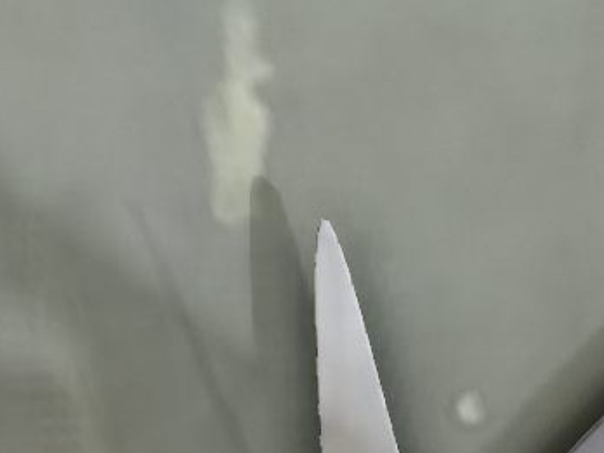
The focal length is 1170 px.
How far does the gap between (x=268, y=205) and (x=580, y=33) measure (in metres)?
0.035

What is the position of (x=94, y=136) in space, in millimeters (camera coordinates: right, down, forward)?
(-20, -9, 118)

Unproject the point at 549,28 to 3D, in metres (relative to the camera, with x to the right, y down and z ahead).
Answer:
(0.024, -0.019, 0.113)

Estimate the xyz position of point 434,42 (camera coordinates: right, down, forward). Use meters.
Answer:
(0.013, -0.018, 0.114)

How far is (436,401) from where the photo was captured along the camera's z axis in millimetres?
117

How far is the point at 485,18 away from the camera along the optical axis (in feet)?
0.373

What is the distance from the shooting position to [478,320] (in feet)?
0.382

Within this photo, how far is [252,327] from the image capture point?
0.119 m

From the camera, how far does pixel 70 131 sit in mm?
119

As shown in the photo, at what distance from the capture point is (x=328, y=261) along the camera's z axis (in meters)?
0.112

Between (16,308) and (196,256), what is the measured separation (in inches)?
0.75

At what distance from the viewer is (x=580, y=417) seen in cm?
11.6

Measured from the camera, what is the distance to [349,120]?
0.116 meters

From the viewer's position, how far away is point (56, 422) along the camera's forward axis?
12.1 cm
